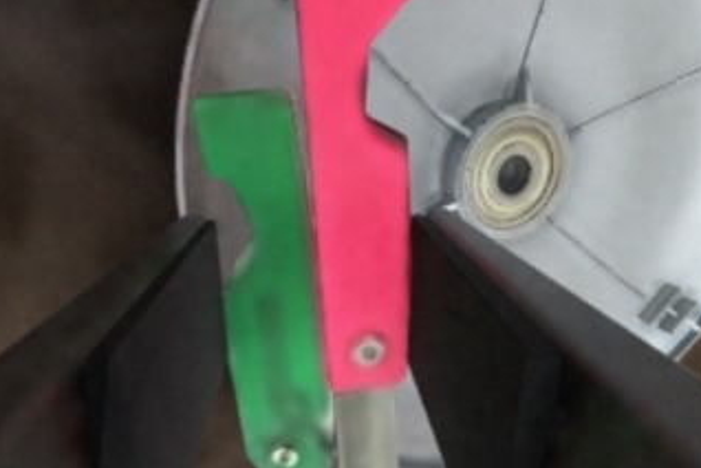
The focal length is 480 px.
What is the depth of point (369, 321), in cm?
9.0
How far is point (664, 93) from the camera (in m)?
0.155
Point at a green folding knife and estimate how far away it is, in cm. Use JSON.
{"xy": [261, 151], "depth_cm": 7.8}
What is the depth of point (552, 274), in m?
0.173
